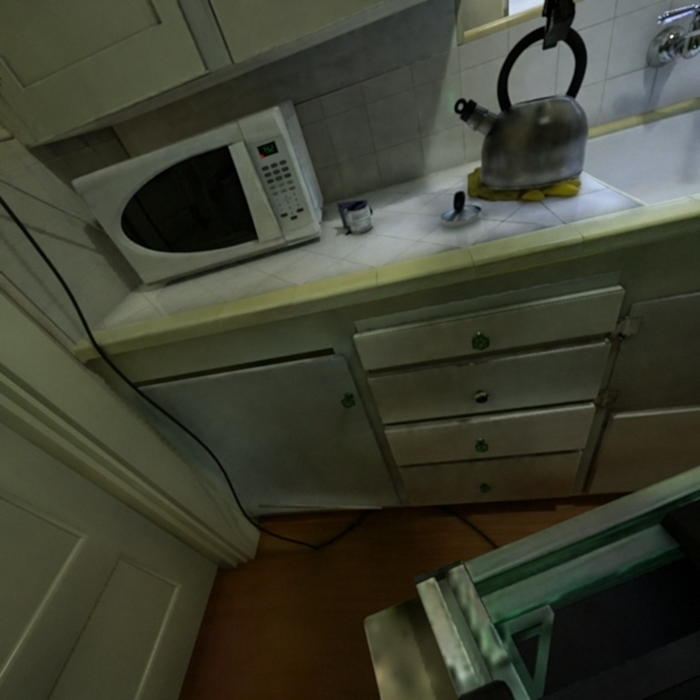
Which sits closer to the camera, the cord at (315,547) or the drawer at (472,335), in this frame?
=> The drawer
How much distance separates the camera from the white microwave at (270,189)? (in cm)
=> 70.7 centimeters
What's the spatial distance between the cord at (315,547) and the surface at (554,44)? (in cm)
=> 138.3 centimeters
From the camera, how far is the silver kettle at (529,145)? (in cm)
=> 60.2 centimeters
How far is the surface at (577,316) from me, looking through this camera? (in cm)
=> 57.5 centimeters
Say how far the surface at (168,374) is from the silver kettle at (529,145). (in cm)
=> 85.8 centimeters
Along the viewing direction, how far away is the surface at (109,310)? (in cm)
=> 81.6 centimeters
